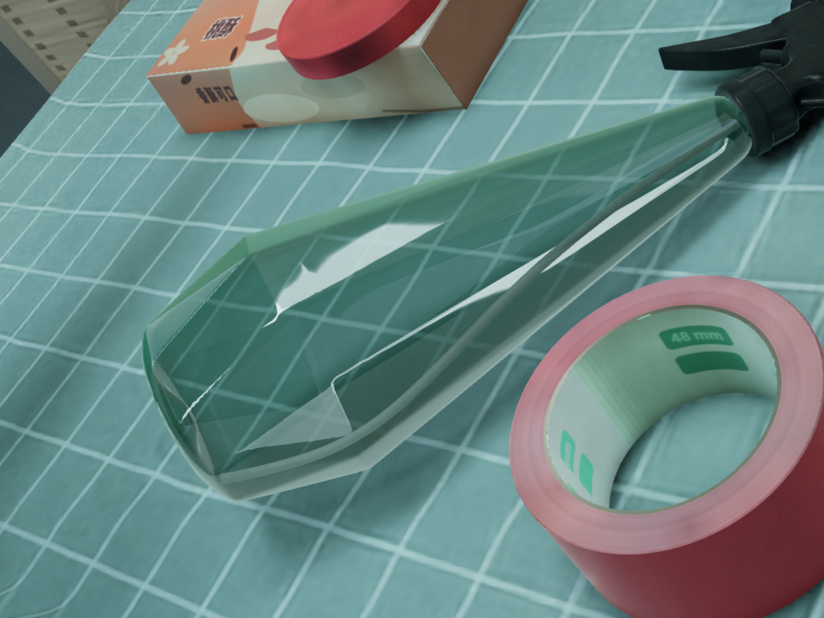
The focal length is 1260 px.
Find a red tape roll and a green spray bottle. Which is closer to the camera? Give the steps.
Red tape roll: pixel (773, 542), depth ≈ 35.1 cm
Green spray bottle: pixel (310, 392), depth ≈ 43.6 cm
Comparison: 35.1 < 43.6
Answer: red tape roll
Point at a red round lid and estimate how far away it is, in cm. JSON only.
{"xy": [393, 4], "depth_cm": 61.5}
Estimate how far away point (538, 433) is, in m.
0.399
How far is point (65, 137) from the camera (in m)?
0.880
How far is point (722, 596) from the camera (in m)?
0.361
